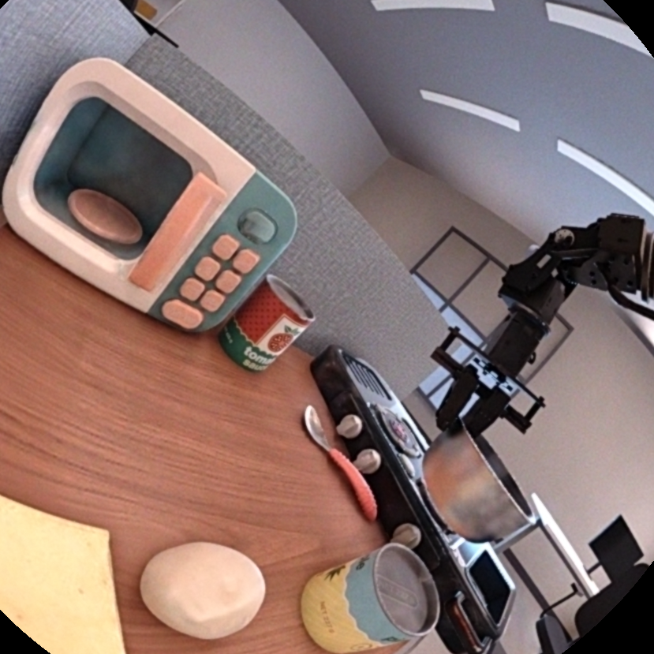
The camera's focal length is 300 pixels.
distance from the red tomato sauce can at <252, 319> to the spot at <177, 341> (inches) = 2.9
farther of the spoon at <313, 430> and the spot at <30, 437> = spoon at <313, 430>
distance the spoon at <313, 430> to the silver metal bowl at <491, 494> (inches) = 7.5
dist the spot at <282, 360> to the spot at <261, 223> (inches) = 7.9
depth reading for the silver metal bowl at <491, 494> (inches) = 5.7
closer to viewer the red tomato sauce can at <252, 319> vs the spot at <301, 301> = red tomato sauce can at <252, 319>
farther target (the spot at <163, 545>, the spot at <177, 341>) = spot at <177, 341>
